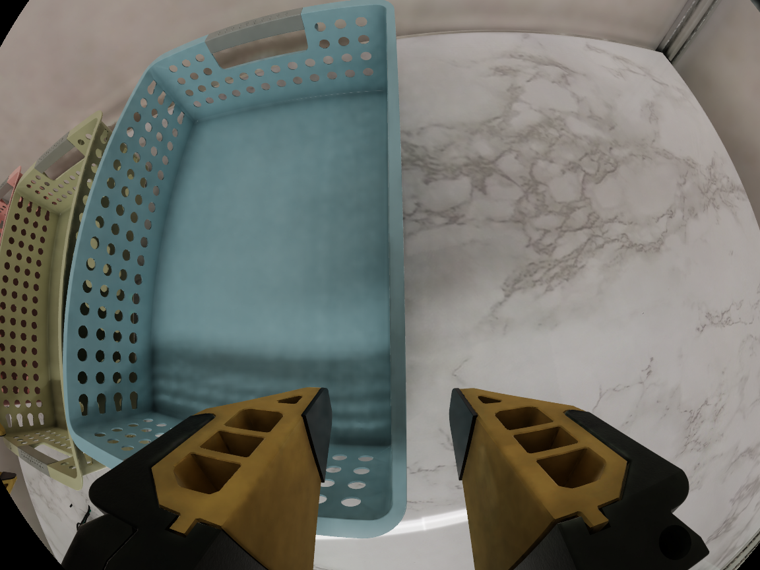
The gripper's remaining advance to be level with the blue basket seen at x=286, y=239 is 129 millimetres.
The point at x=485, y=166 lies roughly 182 millimetres from the fingertips.
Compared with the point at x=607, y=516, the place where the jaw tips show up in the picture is higher.
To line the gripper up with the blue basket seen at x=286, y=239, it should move 71 millimetres left and 15 millimetres up.
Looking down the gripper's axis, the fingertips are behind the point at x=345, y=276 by 112 millimetres.
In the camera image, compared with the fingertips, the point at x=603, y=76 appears higher.
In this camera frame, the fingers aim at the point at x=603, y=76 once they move up.
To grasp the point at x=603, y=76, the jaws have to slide right.
